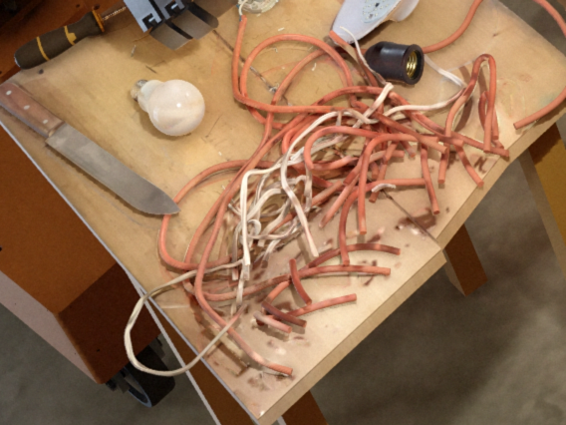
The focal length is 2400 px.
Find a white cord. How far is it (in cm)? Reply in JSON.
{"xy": [242, 224], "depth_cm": 234.1}
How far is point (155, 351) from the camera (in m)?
3.258
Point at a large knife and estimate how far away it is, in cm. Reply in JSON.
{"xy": [44, 120], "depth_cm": 262.6}
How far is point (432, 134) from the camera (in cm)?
237.6
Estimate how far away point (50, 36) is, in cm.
269.1
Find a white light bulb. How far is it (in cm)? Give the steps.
Position in the image: (172, 99)
Opposite edges: (166, 134), (168, 80)
Size in the image = √((168 - 166)² + (134 - 80)²) = 54 px
True size ≈ 5.6 cm
Distance from the camera = focal length × true size / size in the image = 2400 × 5.6 / 54 = 248.9 cm
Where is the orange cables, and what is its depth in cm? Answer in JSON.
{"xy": [378, 140], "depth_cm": 237.7}
